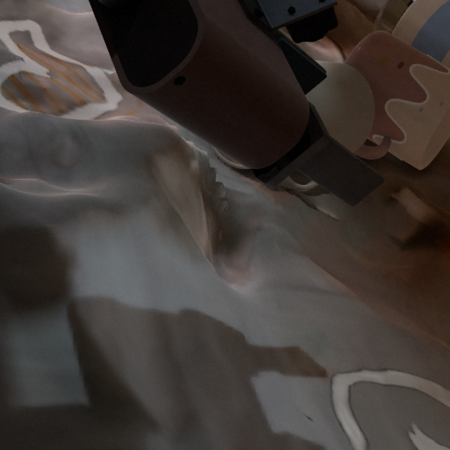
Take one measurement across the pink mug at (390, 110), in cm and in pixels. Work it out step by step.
Actual span: about 9.7 cm
Edge pixels: (364, 157), (423, 53)
Span in the image = sqrt((423 - 364)^2 + (157 - 53)^2) = 120 px
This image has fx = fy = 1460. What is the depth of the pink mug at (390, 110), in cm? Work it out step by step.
Depth = focal length * actual span / span in the image = 1460 * 9.7 / 120 = 118.0 cm
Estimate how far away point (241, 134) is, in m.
0.655
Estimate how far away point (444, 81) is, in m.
1.150
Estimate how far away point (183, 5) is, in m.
0.635
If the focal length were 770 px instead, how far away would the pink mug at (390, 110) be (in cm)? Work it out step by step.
Depth = focal length * actual span / span in the image = 770 * 9.7 / 120 = 62.2 cm
